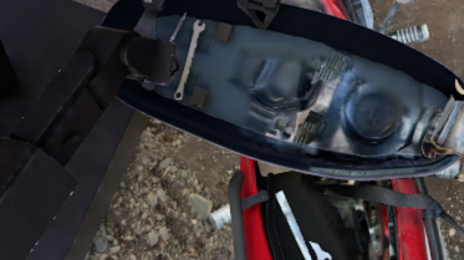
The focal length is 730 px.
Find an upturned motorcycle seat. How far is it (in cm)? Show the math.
Pixel: (392, 95)
Opposite edges: (288, 168), (335, 16)
Span in pixels = √((335 - 288)² + (168 - 16)²) = 159 px
Actual span ≈ 25.6 cm
Depth = focal length × actual span / span in pixels = 730 × 25.6 / 159 = 117.5 cm
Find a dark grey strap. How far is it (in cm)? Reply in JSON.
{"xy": [427, 212], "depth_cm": 110.8}
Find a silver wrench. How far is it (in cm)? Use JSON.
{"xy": [195, 36], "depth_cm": 127.1}
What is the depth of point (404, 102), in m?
1.14
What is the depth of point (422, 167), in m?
1.06
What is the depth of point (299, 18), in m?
1.21
